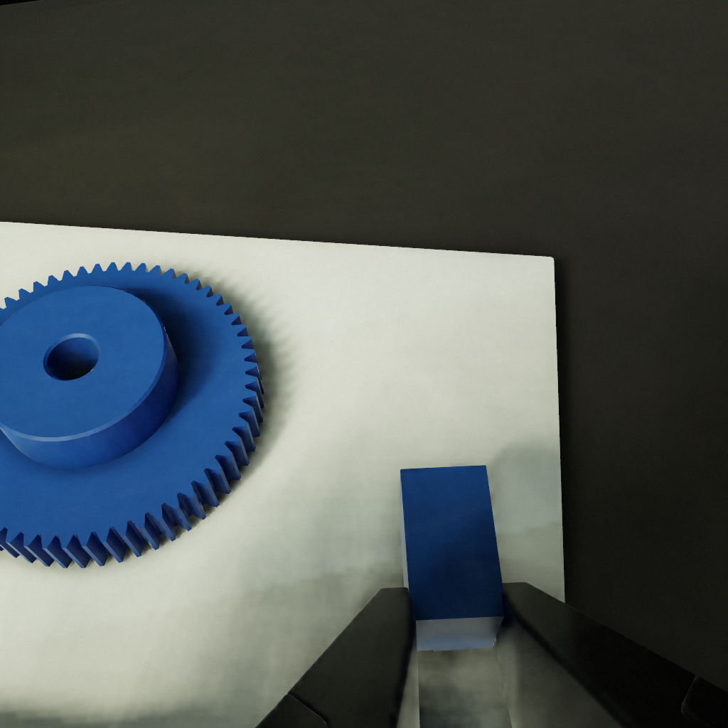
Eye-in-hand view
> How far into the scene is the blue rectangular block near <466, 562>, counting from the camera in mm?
I'd estimate 102 mm.
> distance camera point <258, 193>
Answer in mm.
It's 196 mm away.
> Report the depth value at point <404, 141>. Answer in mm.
Point <404, 141> sits about 205 mm away.
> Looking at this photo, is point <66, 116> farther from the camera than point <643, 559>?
Yes
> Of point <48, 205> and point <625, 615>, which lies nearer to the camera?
Pretty sure it's point <625, 615>.
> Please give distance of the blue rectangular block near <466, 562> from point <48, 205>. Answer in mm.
Somewhere around 148 mm.
